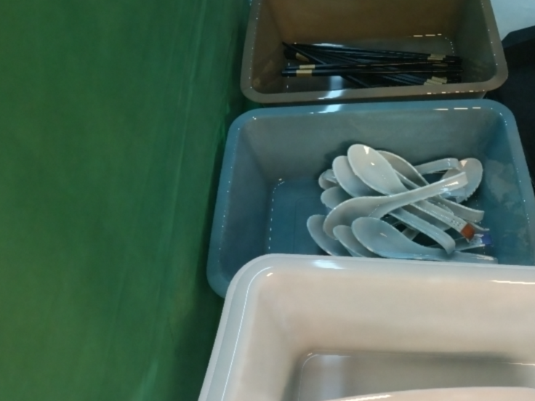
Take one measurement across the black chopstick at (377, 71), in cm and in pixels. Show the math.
Real size: about 23.9 cm
Edges: (281, 73), (463, 70)
Size in the image = sqrt((463 - 281)^2 + (73 - 70)^2) = 182 px
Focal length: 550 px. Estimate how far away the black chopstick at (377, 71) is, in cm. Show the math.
Distance from the camera = focal length * real size / size in the image = 550 * 23.9 / 182 = 72.2 cm
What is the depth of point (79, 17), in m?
0.31
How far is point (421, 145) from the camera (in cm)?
61.7
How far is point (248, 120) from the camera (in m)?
0.59
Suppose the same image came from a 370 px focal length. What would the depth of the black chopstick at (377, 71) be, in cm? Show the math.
Distance from the camera = focal length * real size / size in the image = 370 * 23.9 / 182 = 48.6 cm
